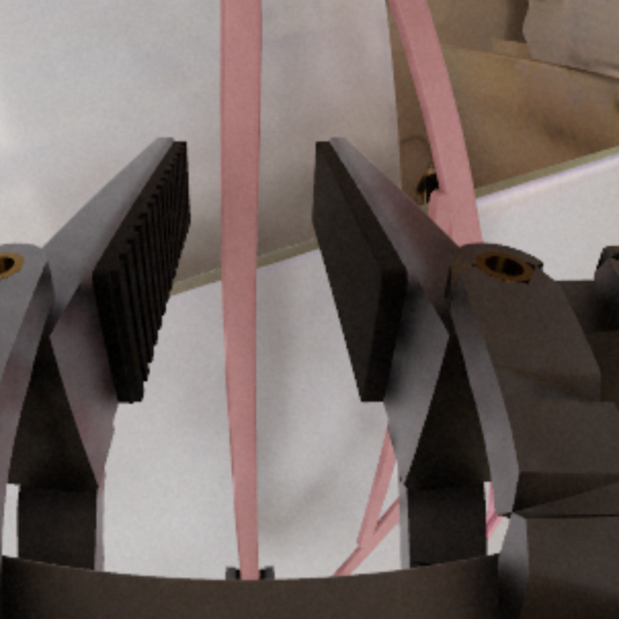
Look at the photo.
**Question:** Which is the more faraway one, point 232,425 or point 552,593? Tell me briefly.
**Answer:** I'd go with point 232,425.

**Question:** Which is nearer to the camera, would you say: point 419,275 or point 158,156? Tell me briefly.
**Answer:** It looks like point 419,275 is nearer.

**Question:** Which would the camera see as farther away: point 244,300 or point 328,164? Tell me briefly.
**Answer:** I'd go with point 244,300.

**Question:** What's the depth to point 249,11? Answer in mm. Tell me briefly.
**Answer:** Its depth is about 94 millimetres.

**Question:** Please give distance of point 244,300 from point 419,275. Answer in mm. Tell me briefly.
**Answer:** I get 88 millimetres.

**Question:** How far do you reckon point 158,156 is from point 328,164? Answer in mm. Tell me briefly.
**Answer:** Looks like 33 millimetres.

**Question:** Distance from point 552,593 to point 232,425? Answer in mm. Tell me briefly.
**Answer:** ~148 millimetres

